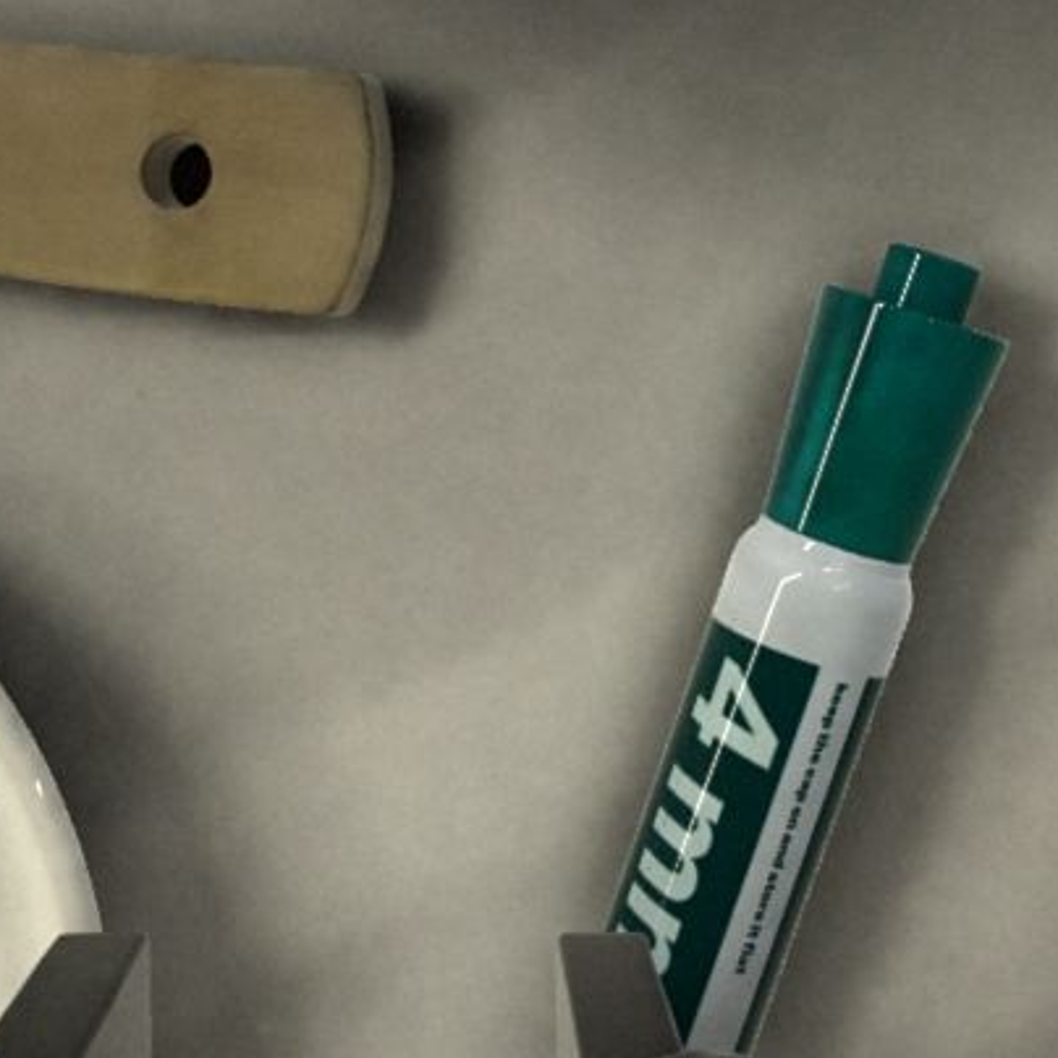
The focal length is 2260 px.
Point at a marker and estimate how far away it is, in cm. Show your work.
Position in the image: (745, 687)
Opposite edges: (660, 760), (835, 822)
Span in the image = sqrt((835 - 660)^2 + (822 - 760)^2) = 186 px
Actual span: about 1.7 cm
Depth = focal length * actual span / span in the image = 2260 * 1.7 / 186 = 20.7 cm
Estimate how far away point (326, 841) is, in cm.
23.6
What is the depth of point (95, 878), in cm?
24.2
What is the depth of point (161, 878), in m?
0.240
